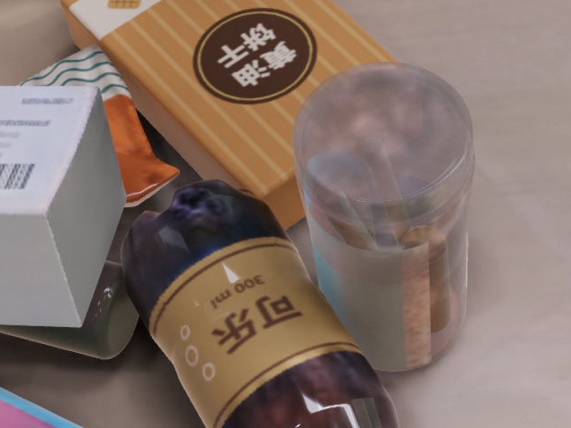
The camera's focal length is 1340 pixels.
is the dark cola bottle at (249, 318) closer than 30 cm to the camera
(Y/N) N.
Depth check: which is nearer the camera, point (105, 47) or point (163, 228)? Point (163, 228).
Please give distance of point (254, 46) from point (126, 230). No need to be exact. 9 cm.
